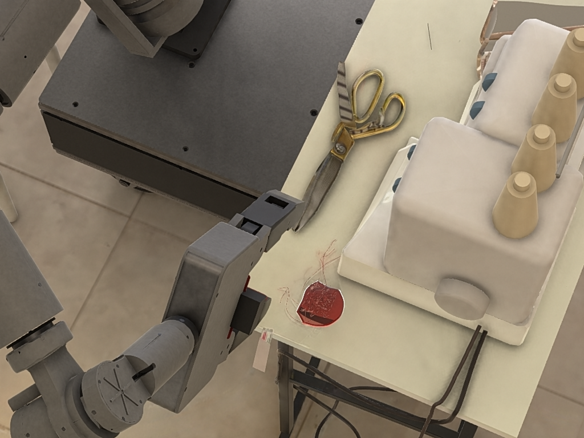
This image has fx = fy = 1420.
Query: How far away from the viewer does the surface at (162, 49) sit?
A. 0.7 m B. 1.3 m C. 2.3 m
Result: C.
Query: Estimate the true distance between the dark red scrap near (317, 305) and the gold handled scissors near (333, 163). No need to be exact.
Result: 0.2 m
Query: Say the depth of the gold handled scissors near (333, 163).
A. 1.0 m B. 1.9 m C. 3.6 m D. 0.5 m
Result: B.
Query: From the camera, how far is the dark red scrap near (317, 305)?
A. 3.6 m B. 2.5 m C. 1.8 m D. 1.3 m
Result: C.
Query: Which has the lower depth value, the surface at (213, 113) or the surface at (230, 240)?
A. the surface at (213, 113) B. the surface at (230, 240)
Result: B.
